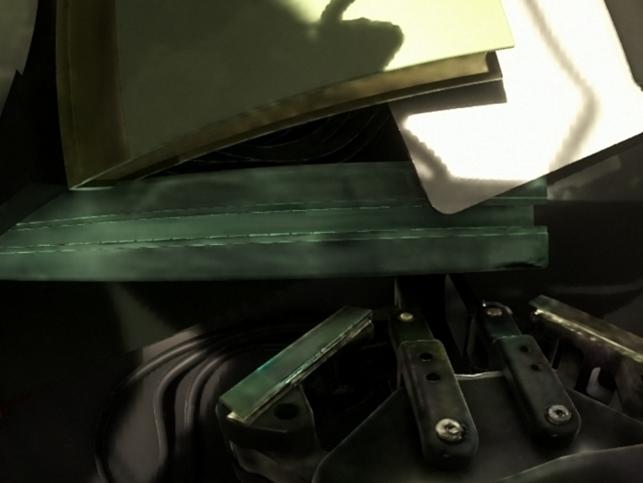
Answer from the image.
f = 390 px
[request] Is pixel (184, 276) nearer to the point the photo was taken from than the cable coil at (199, 346)?
[reply] yep
[request] distance from the cable coil at (199, 346) to pixel (332, 479)? Roughly is fine.
[reply] 13cm
[request] Which is farther away in this picture, pixel (91, 282) or pixel (219, 98)?
[reply] pixel (91, 282)
[request] What's the depth of pixel (549, 134) in this frame? Roughly is fine.
[reply] 11cm
[request] what is distance of pixel (332, 479) to the camera
Roughly is fine.
[reply] 7cm
[request] What depth would a depth sensor at the camera report for pixel (607, 209)? Roughly is fine.
[reply] 17cm
